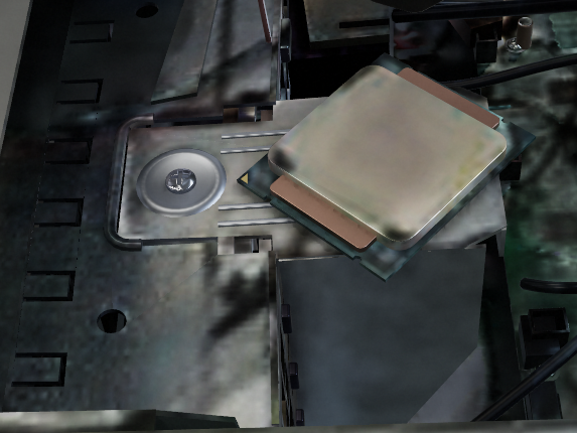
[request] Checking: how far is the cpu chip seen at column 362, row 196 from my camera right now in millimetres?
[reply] approx. 267 mm
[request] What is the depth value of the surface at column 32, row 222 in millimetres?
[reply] approx. 275 mm
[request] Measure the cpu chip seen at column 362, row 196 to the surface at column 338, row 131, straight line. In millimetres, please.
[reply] approx. 21 mm
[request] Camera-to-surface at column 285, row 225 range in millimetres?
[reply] approx. 271 mm
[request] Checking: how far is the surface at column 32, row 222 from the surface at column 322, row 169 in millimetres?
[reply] approx. 67 mm
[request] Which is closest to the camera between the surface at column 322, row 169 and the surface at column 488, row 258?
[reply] the surface at column 322, row 169
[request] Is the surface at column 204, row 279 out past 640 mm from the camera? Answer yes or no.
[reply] no
